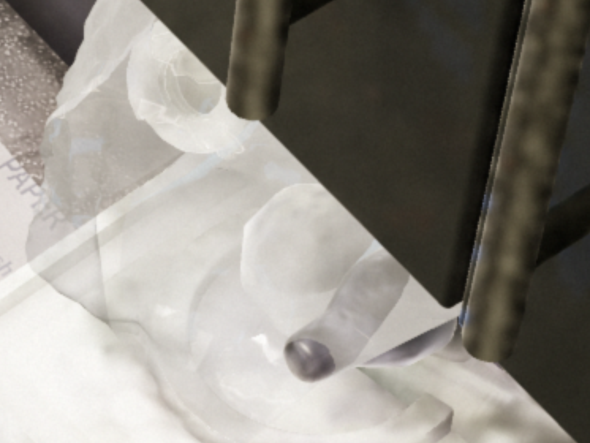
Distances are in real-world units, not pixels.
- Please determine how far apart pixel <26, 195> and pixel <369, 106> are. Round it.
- 86 cm
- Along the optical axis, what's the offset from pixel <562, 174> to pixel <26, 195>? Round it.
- 90 cm
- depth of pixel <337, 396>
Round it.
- 138 cm
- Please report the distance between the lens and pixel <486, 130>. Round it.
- 85 cm
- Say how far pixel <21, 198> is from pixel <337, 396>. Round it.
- 38 cm
